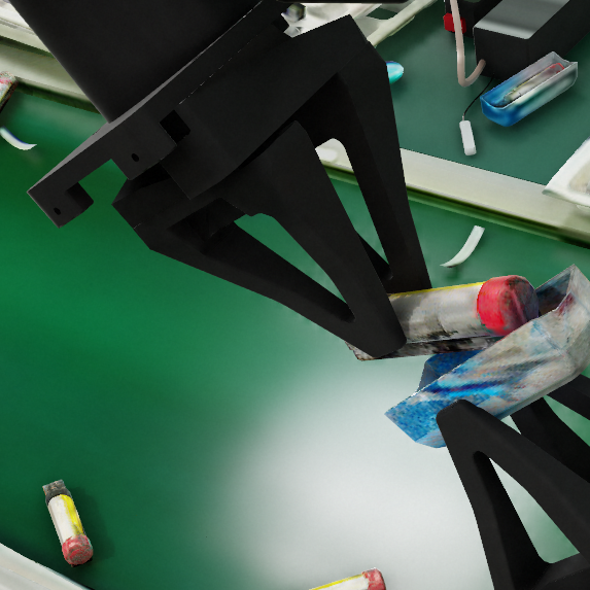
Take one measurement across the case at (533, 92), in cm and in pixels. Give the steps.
True size: about 3.2 cm
Opposite edges: (520, 71), (541, 105)
Apparent size = sqrt((541 - 520)^2 + (105 - 71)^2) = 40 px
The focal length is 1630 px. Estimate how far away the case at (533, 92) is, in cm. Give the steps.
Depth = focal length * true size / apparent size = 1630 * 3.2 / 40 = 130.4 cm
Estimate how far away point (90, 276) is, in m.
1.169
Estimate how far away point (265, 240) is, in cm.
117.3
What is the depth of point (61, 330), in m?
1.128
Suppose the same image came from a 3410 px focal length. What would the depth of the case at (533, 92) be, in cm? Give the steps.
Depth = focal length * true size / apparent size = 3410 * 3.2 / 40 = 272.8 cm
